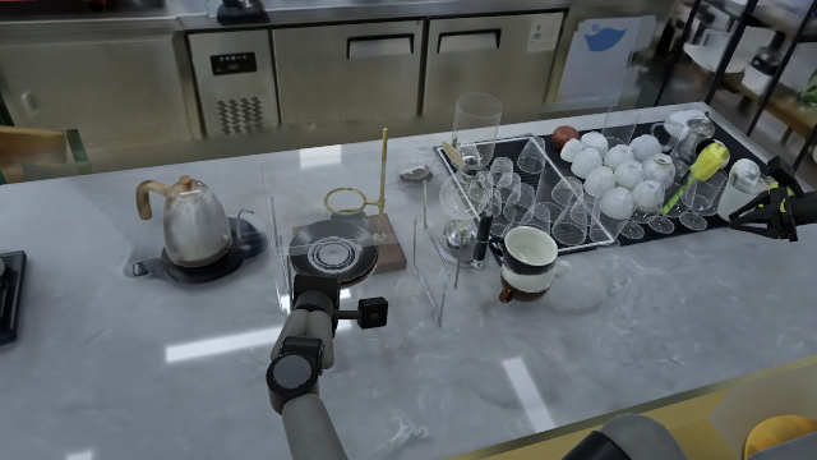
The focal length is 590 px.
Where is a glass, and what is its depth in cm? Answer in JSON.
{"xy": [603, 230], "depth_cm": 132.0}
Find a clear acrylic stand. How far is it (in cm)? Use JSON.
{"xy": [318, 214], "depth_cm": 96.7}
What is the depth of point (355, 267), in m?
1.03
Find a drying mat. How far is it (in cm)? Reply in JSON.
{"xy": [647, 235], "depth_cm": 139.2}
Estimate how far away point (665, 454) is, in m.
0.55
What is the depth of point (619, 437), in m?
0.56
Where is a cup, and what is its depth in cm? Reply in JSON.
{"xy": [518, 240], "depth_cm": 120.1}
